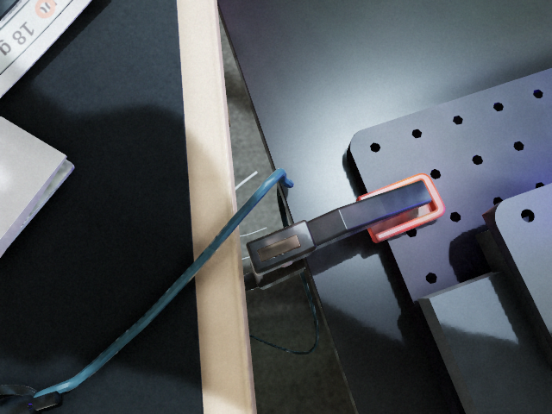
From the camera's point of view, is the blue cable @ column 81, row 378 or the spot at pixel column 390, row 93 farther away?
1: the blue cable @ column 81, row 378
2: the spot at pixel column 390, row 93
2

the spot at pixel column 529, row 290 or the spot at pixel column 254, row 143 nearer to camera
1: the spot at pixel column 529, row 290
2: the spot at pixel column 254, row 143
1

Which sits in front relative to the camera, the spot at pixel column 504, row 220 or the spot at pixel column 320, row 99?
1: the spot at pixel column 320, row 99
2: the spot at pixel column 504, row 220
2

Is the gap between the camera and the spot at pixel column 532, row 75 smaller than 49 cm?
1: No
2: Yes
2

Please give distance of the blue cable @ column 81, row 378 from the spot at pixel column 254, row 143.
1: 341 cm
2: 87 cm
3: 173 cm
2

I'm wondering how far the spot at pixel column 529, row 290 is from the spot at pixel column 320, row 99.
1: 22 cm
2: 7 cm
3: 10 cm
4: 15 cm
4

